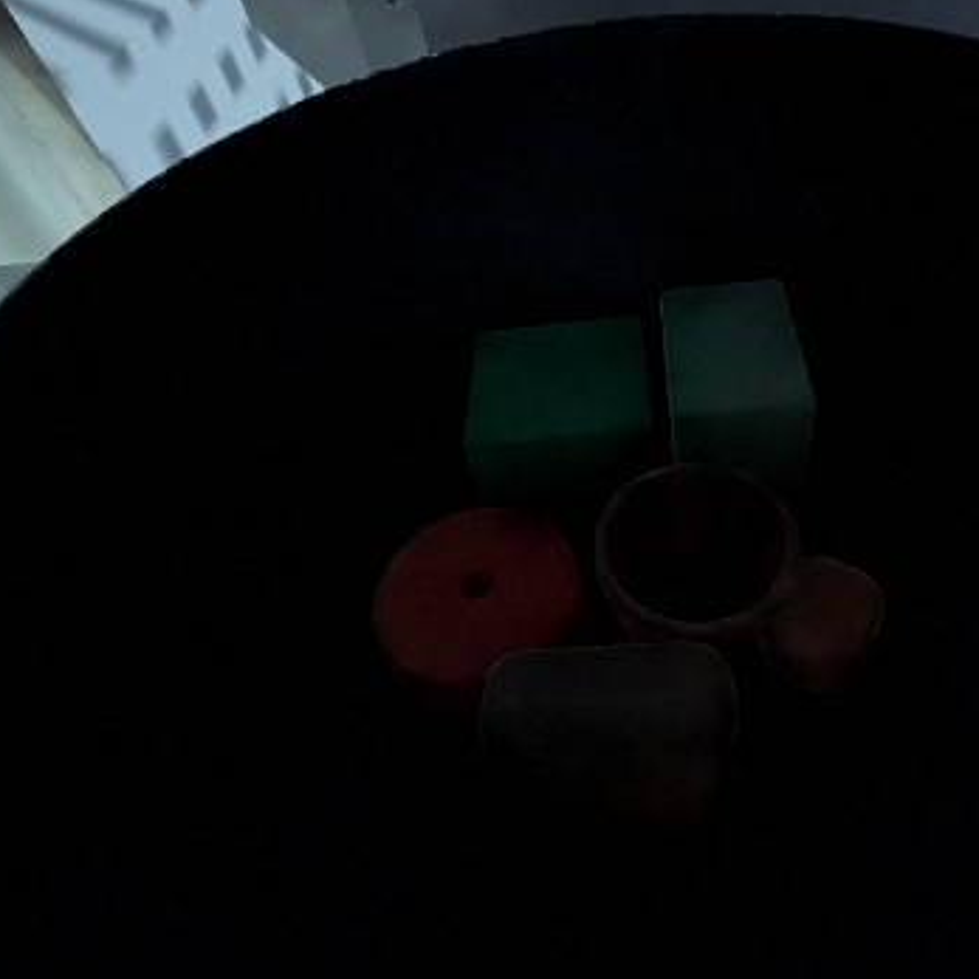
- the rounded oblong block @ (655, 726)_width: 3 cm
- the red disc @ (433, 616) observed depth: 12 cm
